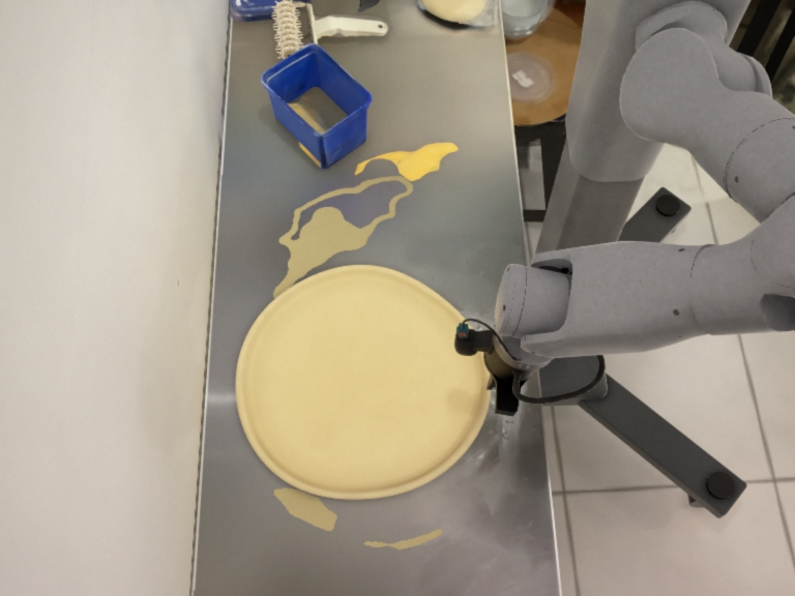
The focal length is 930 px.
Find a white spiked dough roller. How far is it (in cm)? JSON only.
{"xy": [328, 27], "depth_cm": 150.4}
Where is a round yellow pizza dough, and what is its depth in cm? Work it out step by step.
Pixel: (344, 393)
Edges: (306, 278), (412, 489)
Span in pixels = √((412 − 306)² + (489 − 278)²) = 236 px
Physical span ≈ 33.7 cm
Distance = focal length × physical span / span in pixels = 930 × 33.7 / 236 = 132.8 cm
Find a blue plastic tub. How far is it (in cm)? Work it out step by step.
Pixel: (296, 68)
Edges: (282, 60), (359, 145)
Span in pixels = √((359 − 282)² + (145 − 60)²) = 115 px
Physical span ≈ 16.8 cm
Distance = focal length × physical span / span in pixels = 930 × 16.8 / 115 = 135.9 cm
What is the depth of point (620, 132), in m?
1.24
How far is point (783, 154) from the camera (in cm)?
81.6
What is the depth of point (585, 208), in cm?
145.0
